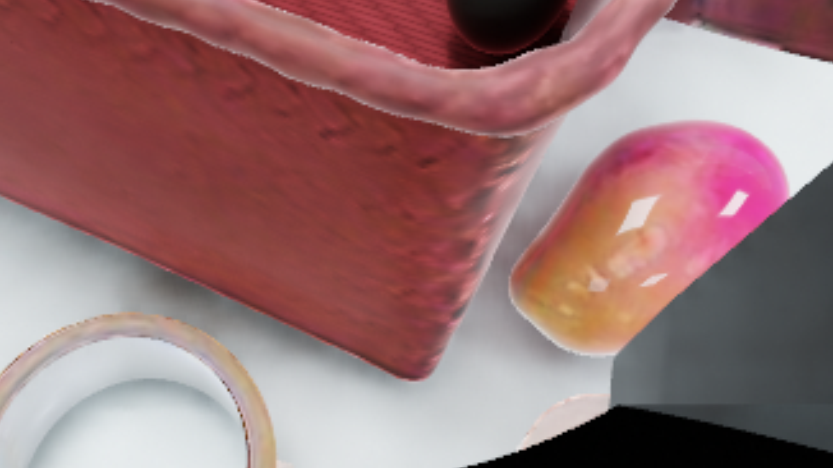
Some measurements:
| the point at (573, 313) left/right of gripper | right |
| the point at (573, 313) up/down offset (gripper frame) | down 7.4 centimetres |
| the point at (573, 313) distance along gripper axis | 19.0 centimetres |
